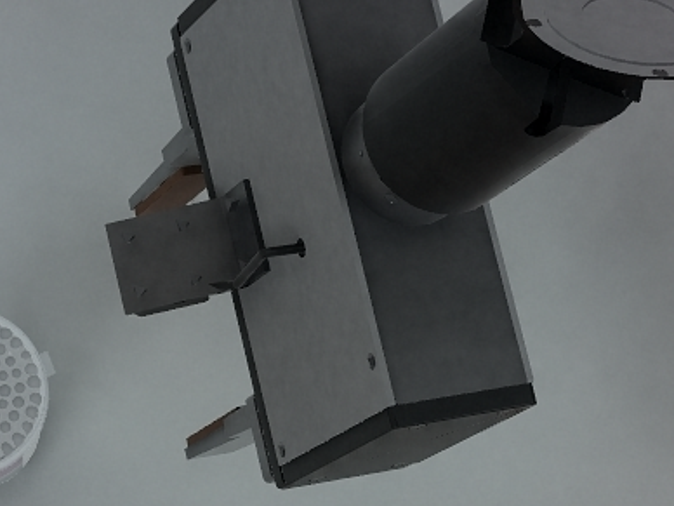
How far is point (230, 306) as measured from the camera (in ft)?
3.32

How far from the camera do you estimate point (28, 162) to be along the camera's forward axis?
39.93 inches

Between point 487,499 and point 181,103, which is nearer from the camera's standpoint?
point 181,103

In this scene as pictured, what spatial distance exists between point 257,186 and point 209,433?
4.66 inches

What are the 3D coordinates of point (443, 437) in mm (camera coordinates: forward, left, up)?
(744, -29, -50)

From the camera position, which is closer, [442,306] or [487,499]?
[442,306]

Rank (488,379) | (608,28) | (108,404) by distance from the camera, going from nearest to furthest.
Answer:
(608,28), (488,379), (108,404)

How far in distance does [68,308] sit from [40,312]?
0.034 feet

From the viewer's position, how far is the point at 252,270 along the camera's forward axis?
748mm

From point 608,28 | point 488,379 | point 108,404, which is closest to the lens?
point 608,28

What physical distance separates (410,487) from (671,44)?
41.2 cm

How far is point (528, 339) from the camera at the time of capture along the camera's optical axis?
1.02 metres

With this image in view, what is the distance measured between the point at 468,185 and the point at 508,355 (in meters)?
0.06

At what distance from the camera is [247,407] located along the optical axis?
2.605 feet

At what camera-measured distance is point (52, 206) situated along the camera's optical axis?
1.01m

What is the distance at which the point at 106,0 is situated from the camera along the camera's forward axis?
3.378 ft

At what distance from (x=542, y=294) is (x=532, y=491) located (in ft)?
0.24

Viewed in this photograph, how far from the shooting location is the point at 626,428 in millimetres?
1017

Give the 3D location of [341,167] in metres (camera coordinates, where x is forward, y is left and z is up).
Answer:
(0.718, -0.001, 0.022)

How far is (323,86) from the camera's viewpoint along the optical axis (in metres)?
0.72

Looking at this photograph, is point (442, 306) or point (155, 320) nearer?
point (442, 306)

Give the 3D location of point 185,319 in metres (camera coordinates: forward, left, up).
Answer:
(1.009, 0.056, -0.025)

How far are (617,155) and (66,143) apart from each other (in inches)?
8.23
